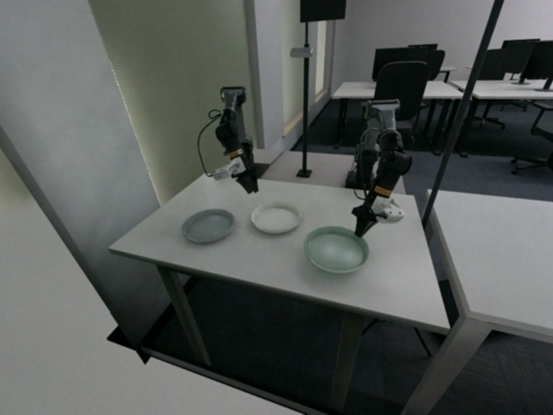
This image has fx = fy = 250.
Prompt: please estimate depth for the green shallow dish seen at 325,243
1. 19.2 inches 2. 29.6 inches
Response: 2

Prompt: Which of the spot at 363,356 or the off-white shallow dish seen at 266,217 is the shorter distance from the camera?
1. the off-white shallow dish seen at 266,217 2. the spot at 363,356
Response: 1

Prompt: how far is the green shallow dish seen at 325,243 from the spot at 406,289 in real life
1. 3.0 inches 2. 16.7 inches 3. 9.5 inches 4. 5.4 inches
Response: 3

Prompt: For this image, determine the depth of the grey shallow dish seen at 197,227.
1. 18.7 inches 2. 9.9 inches 3. 35.2 inches
Response: 3

Prompt: How much distance lies between the grey shallow dish seen at 197,227 and the off-white shallow dish seen at 266,217, point to point?
1. 5.3 inches 2. 9.9 inches
Response: 2

Prompt: Determine whether the spot at 371,225 is positioned farther from the camera than the spot at 103,151.
1. Yes 2. No
Response: 2

Prompt: Between the spot at 103,151 and the spot at 309,343, what's the distance?
1. 28.4 inches 2. 153.7 inches 3. 87.5 inches 4. 49.8 inches
Response: 4

